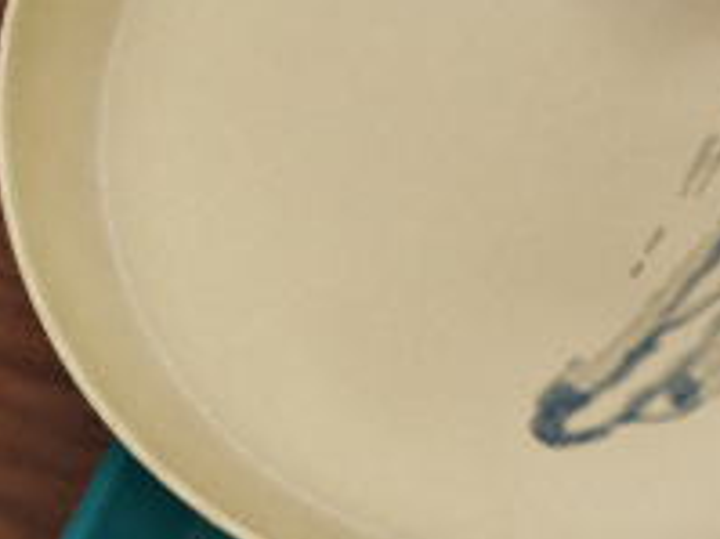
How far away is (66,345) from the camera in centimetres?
36.9

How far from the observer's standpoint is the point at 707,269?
1.255 feet

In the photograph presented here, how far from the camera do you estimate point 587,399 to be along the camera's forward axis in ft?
1.24

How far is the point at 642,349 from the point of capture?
37.9 cm

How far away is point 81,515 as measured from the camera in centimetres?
38.2
